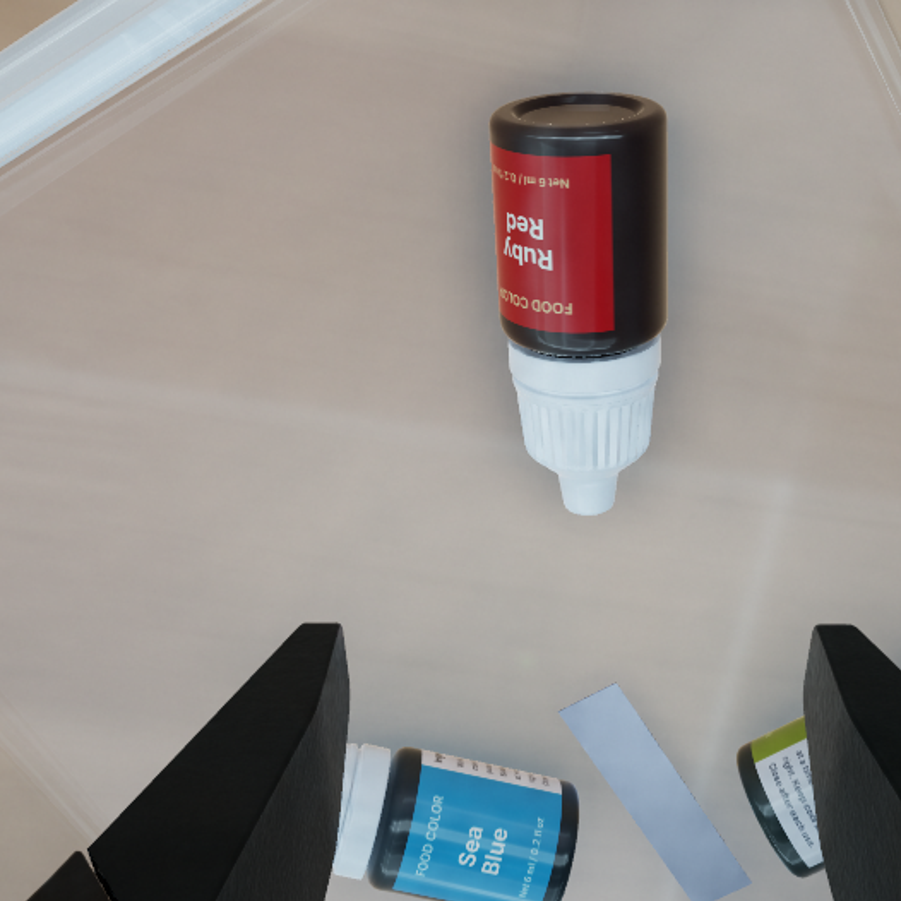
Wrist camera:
Along the gripper's axis, how far is the blue-labeled food color bottle at (411, 797) ahead of the jaws? (in centimeters) Digits only.
Answer:
2.8
Measure the sideways offset of the blue-labeled food color bottle at (411, 797) from the jaws. (in centimeters) Digits only. Positive means right.
Answer:
-2.0
What is the distance that the fingertips are from the red-labeled food color bottle at (569, 175)? (in centimeters) Digits only.
Answer:
5.0
how far is the spot at pixel (608, 725) away from the gripper tips
(in centimeters) Digits only.
Answer:
7.7
Work out how far the spot at pixel (634, 792) is from the camera's viewpoint. (in centimeters) Digits only.
Answer:
21.4
